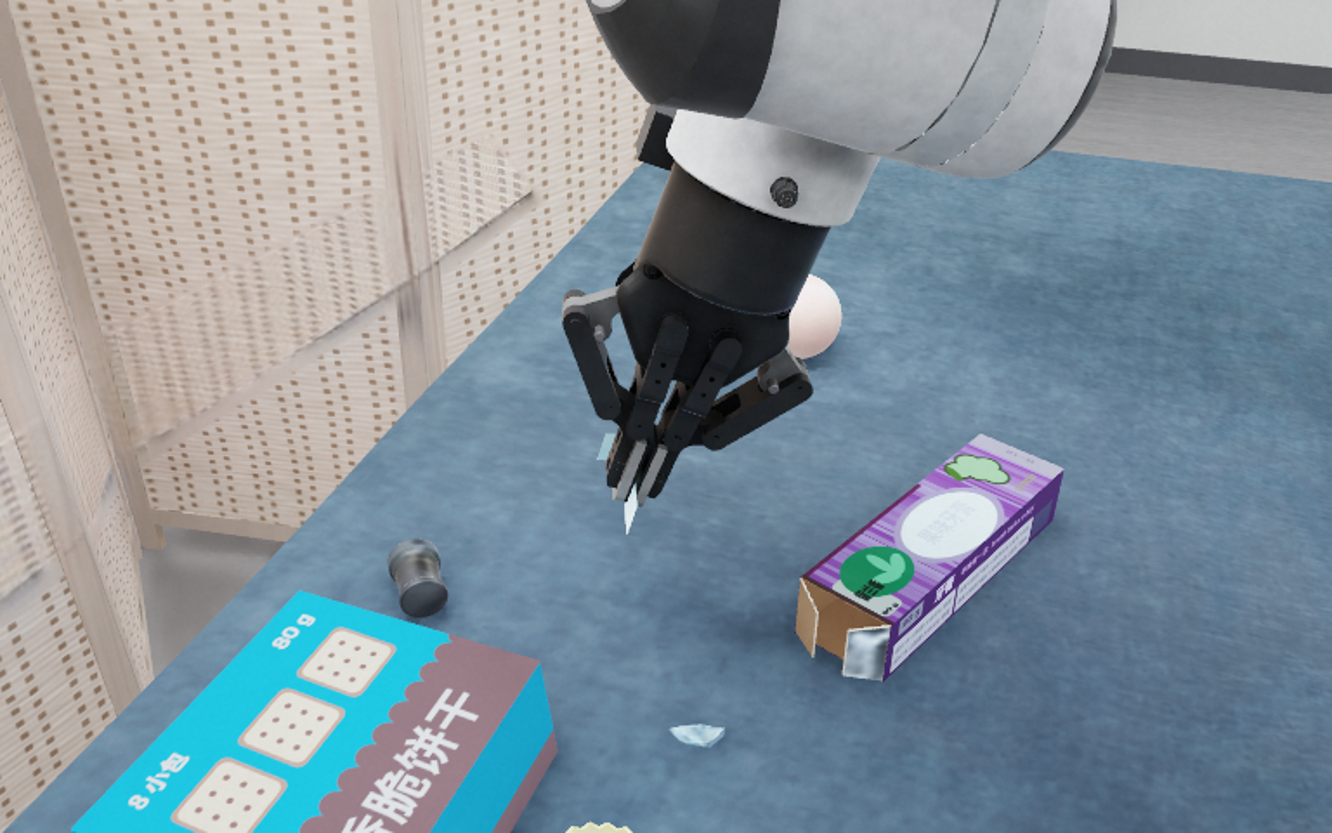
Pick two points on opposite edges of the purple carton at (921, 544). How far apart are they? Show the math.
Real size ≈ 6.7 cm
Opposite edges: (887, 508), (971, 598)
Size in the image = √((971 − 887)² + (598 − 508)²) = 123 px
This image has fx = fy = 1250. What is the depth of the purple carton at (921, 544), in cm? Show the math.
Distance from the camera = focal length × real size ÷ size in the image = 1250 × 6.7 ÷ 123 = 68.1 cm
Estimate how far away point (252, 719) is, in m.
0.55
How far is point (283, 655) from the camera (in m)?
0.58
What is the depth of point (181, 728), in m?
0.54
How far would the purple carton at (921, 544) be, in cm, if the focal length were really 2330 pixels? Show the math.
Distance from the camera = focal length × real size ÷ size in the image = 2330 × 6.7 ÷ 123 = 126.9 cm
